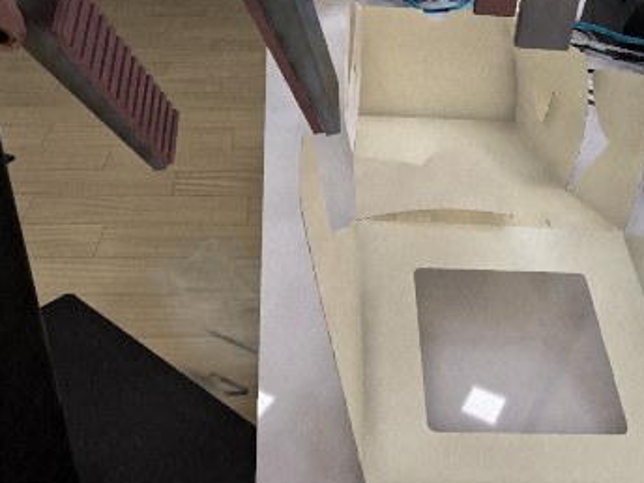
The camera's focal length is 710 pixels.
What depth would a depth sensor at the camera report for the spot at [633, 427]?
A. 0.884 meters B. 0.154 meters C. 0.494 meters D. 0.276 meters
D
Seen from the camera, which is farther off, the cream cardboard box at [629, 394] or the spot at [15, 332]?
A. the spot at [15, 332] B. the cream cardboard box at [629, 394]
A
quick q: the spot at [85, 214] under 0.8 meters from the cam?
A. No B. Yes
A
